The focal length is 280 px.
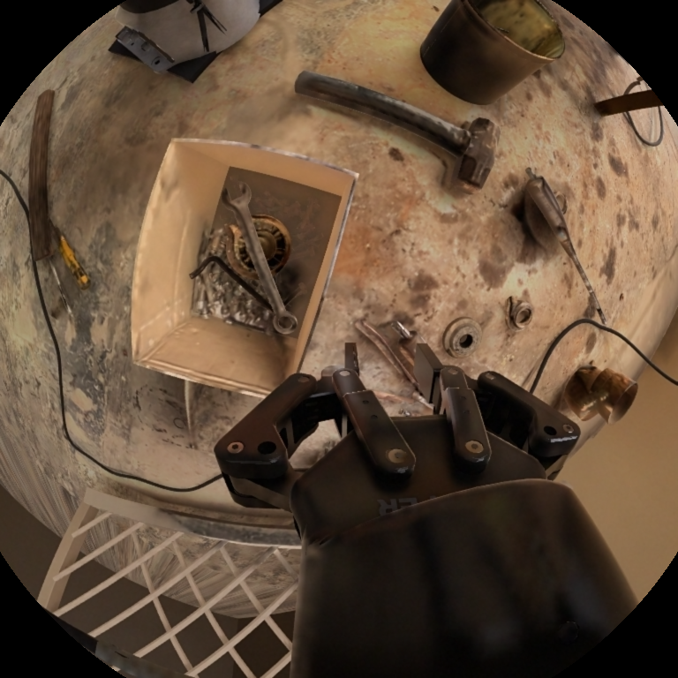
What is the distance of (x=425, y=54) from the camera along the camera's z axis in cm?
18.2

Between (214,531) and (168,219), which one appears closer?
(168,219)

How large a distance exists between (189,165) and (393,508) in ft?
0.806

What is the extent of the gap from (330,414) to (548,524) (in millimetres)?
103

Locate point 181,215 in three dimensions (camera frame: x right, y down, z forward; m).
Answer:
(-0.133, -0.104, 0.191)

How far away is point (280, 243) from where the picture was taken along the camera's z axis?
0.861 feet

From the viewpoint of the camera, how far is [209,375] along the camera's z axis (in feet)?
0.654

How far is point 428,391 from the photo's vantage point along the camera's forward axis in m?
0.140

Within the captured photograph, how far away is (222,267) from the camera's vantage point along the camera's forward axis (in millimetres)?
263

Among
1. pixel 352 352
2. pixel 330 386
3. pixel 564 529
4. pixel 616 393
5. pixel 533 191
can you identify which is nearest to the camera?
pixel 564 529

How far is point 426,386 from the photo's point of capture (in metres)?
0.143

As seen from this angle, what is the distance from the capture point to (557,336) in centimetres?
35.0

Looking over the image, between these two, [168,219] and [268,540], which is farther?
[268,540]

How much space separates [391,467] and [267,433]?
0.137ft

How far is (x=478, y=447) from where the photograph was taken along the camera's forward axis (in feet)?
0.233

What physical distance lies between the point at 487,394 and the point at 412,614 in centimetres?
11.2

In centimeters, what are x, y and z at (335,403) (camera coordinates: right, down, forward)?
(-0.2, 2.9, 12.2)
